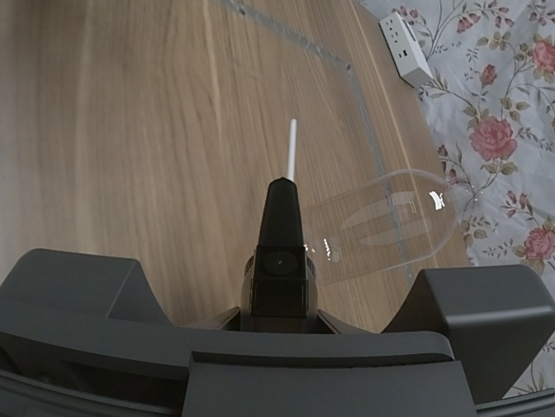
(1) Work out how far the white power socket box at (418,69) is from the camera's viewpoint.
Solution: Roughly 63.1cm
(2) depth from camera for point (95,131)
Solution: Roughly 20.1cm
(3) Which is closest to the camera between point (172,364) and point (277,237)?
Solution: Point (172,364)
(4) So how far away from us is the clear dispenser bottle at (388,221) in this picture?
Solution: Roughly 22.7cm
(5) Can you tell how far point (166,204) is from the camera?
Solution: Roughly 22.5cm
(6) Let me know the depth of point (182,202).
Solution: Roughly 23.4cm
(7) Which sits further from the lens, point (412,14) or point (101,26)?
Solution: Point (412,14)
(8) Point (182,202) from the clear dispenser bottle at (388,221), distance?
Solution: Roughly 12.4cm
